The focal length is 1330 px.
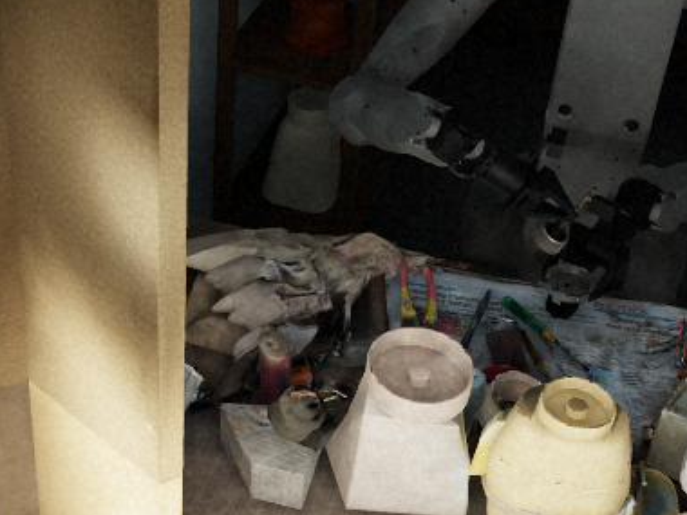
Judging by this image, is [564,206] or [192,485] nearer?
[192,485]

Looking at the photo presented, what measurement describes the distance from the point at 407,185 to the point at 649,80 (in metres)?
1.311

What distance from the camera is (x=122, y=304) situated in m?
1.189

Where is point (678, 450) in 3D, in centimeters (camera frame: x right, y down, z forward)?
(44.8, 25.8, 179.4)

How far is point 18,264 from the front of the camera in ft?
4.230

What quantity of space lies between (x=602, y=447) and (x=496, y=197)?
1.365 metres

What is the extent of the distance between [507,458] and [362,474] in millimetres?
192

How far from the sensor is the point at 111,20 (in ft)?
3.313

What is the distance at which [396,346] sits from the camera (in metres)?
1.635

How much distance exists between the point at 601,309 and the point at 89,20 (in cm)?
124.3

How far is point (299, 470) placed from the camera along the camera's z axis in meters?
1.689

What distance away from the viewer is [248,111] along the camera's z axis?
129.59 inches

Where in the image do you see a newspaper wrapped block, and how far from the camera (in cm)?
(246,436), 172.2 cm

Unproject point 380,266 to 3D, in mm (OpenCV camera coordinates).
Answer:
(57, 14, 2064)

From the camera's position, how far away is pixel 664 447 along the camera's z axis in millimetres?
1804

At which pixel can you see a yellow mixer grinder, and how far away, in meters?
(588, 497), 1.591 meters

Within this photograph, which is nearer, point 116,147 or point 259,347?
point 116,147

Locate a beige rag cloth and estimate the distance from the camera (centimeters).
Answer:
(261, 273), 193.5 centimeters

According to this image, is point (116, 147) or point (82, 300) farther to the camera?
point (82, 300)

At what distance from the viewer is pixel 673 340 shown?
2011mm
